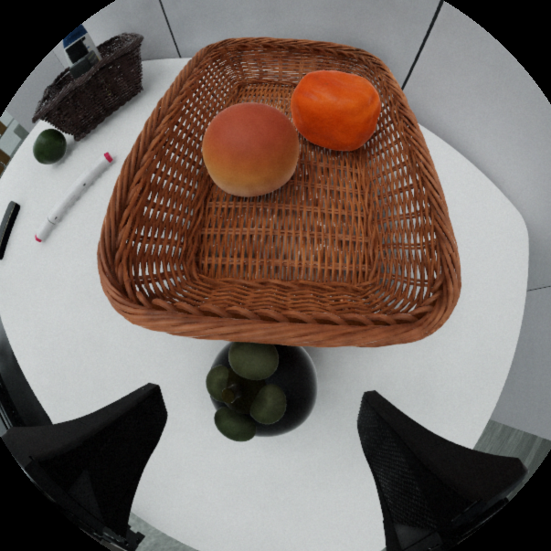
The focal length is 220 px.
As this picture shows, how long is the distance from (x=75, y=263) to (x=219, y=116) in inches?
8.16

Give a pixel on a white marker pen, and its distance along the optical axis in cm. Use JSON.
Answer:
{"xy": [83, 183], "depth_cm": 17.8}

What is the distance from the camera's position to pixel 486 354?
142mm

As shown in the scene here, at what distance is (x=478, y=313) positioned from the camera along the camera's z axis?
15.1 centimetres

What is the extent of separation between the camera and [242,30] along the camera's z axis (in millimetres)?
181

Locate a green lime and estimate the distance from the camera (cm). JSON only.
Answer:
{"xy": [59, 154], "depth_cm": 19.1}

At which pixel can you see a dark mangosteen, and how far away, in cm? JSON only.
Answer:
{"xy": [267, 405], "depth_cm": 8.5}

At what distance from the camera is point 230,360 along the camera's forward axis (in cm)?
9.5

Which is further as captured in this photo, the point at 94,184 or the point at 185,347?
the point at 94,184

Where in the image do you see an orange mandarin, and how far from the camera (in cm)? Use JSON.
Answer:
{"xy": [330, 113], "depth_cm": 12.0}

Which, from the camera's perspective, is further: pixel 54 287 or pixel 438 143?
pixel 438 143

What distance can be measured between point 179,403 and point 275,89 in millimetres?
319

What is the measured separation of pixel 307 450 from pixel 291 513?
83 millimetres

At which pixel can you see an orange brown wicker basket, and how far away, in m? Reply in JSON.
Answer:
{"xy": [211, 321], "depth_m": 0.088}

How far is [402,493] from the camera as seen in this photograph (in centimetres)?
3.5

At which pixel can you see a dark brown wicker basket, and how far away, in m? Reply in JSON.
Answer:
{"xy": [88, 119], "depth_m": 0.186}

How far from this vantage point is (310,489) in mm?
124

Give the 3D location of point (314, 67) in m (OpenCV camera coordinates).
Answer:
(0.043, -0.236, 0.169)

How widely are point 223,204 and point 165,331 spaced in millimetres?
106

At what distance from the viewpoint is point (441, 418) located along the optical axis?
0.434 feet

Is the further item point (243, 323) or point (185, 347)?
point (185, 347)

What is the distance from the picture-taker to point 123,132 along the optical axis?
20.6cm

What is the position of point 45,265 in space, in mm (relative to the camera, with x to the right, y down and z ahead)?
(-289, -13, 170)
